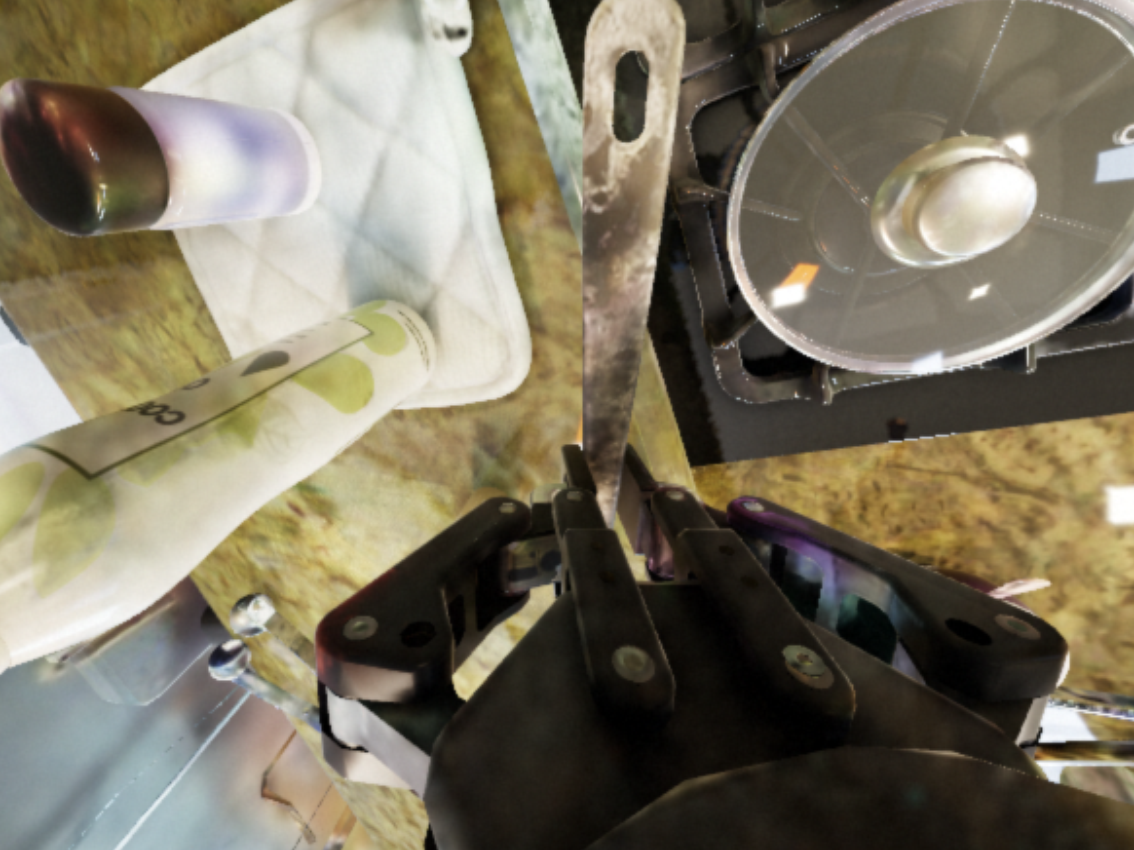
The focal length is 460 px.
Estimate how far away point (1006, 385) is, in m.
0.317
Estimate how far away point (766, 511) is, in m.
0.116
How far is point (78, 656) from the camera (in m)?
1.369
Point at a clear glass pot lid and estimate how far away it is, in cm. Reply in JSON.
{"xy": [953, 176], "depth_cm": 20.1}
